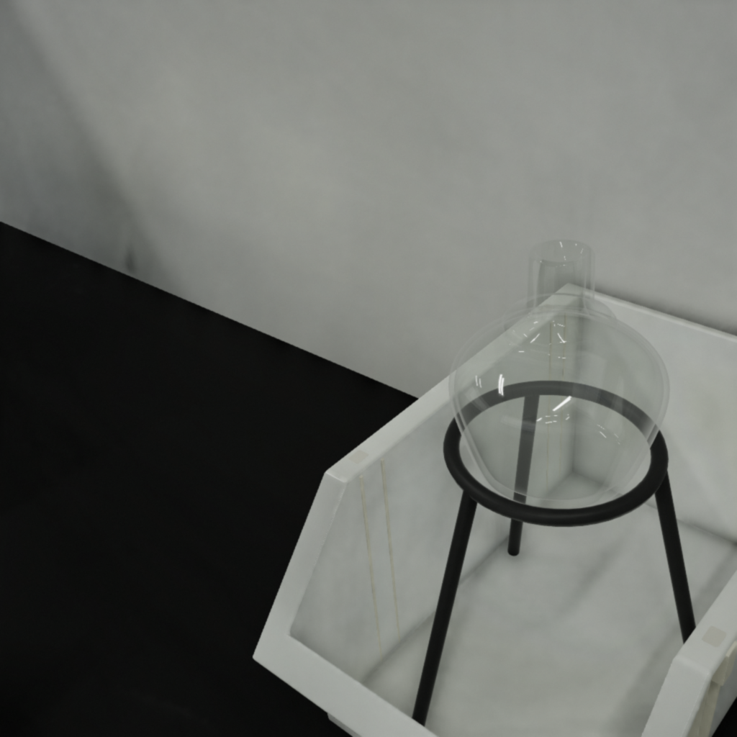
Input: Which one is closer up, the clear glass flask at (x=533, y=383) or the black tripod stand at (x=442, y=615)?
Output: the clear glass flask
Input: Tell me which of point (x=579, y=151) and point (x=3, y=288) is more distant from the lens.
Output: point (x=3, y=288)
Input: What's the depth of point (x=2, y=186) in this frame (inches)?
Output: approximately 31.7 inches
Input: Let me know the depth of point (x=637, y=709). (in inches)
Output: approximately 15.3 inches
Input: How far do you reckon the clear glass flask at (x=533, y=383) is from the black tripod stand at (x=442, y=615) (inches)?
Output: approximately 4.0 inches
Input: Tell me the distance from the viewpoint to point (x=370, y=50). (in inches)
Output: approximately 18.8 inches
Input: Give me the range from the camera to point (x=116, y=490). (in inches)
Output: approximately 20.9 inches
